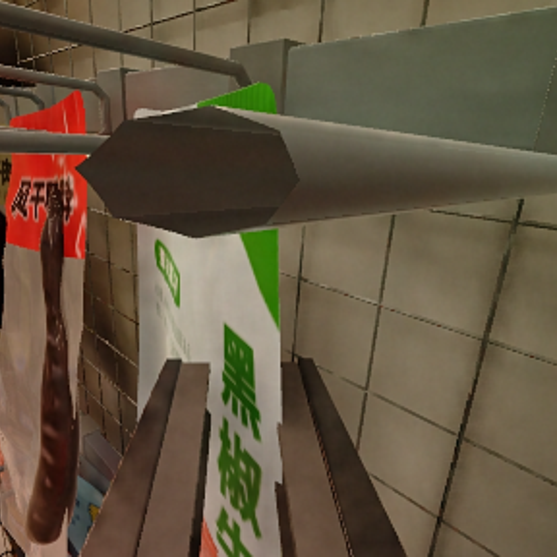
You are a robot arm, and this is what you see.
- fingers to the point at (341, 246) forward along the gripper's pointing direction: 12.1 cm.
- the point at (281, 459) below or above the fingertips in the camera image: Below.
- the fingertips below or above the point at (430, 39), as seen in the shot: Below.
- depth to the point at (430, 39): 10.9 cm.
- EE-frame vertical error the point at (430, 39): Up: 9.0 cm.
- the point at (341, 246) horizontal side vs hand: Right.
